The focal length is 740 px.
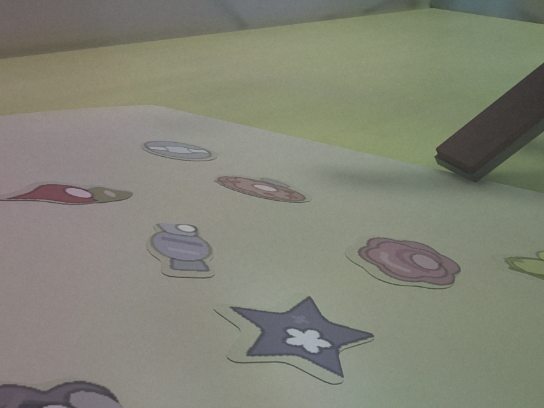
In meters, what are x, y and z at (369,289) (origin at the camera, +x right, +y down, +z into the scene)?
(0.019, 0.017, 0.147)

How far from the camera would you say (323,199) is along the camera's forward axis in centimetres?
20.0

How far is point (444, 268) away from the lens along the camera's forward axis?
0.162 meters

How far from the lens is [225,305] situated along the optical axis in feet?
0.431

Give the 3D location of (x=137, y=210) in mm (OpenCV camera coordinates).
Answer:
(-31, 2, 171)

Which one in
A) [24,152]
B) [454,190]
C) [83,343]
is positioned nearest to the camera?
[83,343]

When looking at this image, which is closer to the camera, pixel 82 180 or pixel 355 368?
pixel 355 368

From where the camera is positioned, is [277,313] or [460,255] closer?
[277,313]

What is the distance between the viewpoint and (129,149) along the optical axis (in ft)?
0.729

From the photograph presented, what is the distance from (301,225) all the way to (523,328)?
0.190ft

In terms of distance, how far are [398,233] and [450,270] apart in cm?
2.2

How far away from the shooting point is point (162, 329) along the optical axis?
0.398 ft

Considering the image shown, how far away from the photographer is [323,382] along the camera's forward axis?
113 millimetres

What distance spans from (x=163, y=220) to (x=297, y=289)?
41mm

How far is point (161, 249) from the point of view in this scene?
0.494 ft

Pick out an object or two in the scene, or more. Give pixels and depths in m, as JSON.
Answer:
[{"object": "star sticker", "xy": [266, 335], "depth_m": 0.123}, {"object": "sweet sticker", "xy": [183, 244], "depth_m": 0.155}, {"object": "pink wavy-edged sticker", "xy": [386, 257], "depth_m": 0.164}, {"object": "red pointed sticker", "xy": [52, 194], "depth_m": 0.172}, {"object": "round blue-grey sticker", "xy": [177, 149], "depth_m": 0.230}, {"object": "doughnut sticker", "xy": [289, 194], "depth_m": 0.199}]

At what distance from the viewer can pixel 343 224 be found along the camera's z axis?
18.2 centimetres
